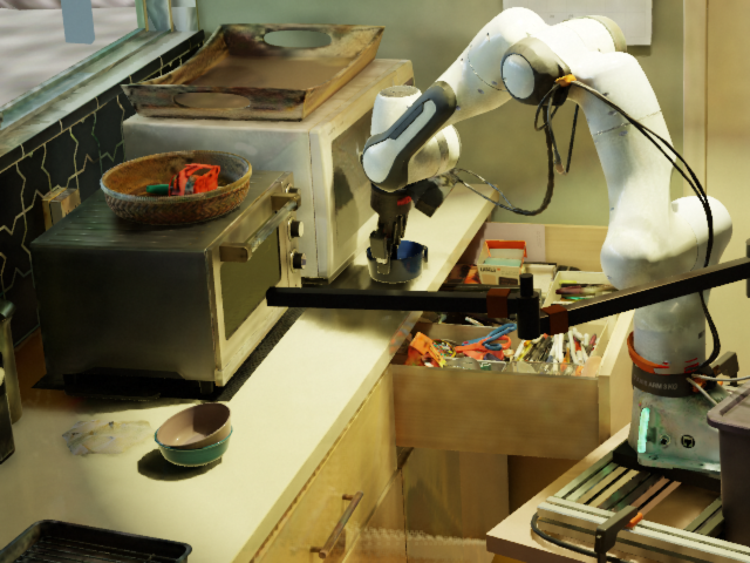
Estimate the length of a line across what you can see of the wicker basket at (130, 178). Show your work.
Actual size ≈ 23.3 cm
Opposite edges: (105, 193), (249, 182)
Size in pixels = sqrt((249 - 105)^2 + (193 - 182)^2) = 144 px
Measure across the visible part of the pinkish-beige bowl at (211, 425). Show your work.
Actual size ≈ 11.7 cm
Opposite edges: (155, 437), (230, 418)
Size in pixels = sqrt((230 - 155)^2 + (437 - 418)^2) = 77 px
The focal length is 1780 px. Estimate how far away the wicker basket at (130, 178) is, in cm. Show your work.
Distance from the camera = focal length * actual size / size in pixels = 1780 * 23.3 / 144 = 288.0 cm
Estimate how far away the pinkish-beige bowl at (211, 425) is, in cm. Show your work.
Distance from the camera = focal length * actual size / size in pixels = 1780 * 11.7 / 77 = 270.5 cm
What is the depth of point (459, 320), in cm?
361.4
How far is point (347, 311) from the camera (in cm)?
316.5
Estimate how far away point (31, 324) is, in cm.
315.1
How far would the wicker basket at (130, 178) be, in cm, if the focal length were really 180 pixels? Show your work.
Distance from the camera = focal length * actual size / size in pixels = 180 * 23.3 / 144 = 29.1 cm
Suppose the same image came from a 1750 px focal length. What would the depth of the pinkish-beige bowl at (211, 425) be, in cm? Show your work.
Distance from the camera = focal length * actual size / size in pixels = 1750 * 11.7 / 77 = 265.9 cm
